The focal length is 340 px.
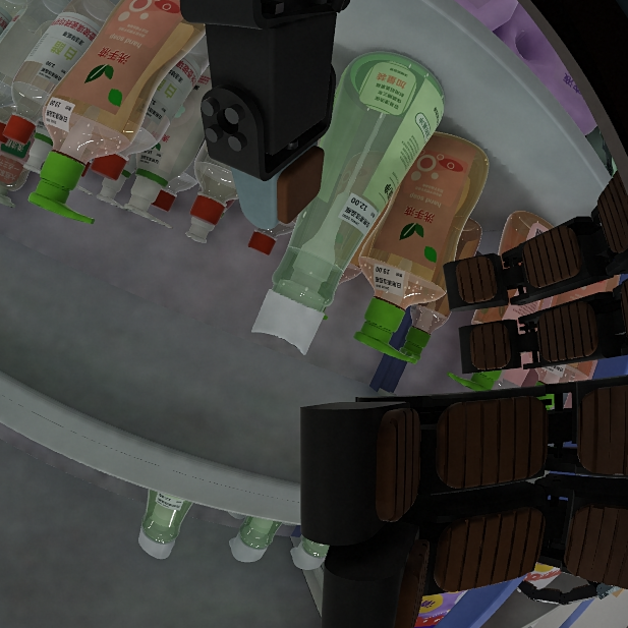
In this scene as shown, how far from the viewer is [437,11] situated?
5.31 inches

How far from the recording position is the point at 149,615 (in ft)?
0.759

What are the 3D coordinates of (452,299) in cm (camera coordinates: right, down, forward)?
(5.6, -0.6, 12.8)

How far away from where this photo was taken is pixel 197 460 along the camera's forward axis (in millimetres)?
134

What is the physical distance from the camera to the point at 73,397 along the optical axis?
0.124m

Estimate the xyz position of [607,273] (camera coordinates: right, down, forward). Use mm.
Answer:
(94, -13, 78)

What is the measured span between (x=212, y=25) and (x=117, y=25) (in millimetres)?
217

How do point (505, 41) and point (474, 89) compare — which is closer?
point (474, 89)

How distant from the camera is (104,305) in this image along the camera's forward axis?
0.950 ft

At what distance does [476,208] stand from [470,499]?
39.8cm

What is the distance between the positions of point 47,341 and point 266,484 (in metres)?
0.152

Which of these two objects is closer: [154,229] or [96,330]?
[96,330]

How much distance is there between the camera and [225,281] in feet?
1.498

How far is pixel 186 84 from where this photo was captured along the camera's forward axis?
0.801 ft

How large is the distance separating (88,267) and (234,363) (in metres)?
0.276

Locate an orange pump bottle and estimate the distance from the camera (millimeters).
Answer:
[122,98], 167 millimeters

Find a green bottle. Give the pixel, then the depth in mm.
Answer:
(377, 96), 189 mm

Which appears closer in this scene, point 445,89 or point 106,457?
point 106,457

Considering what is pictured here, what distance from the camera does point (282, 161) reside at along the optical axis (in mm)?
75
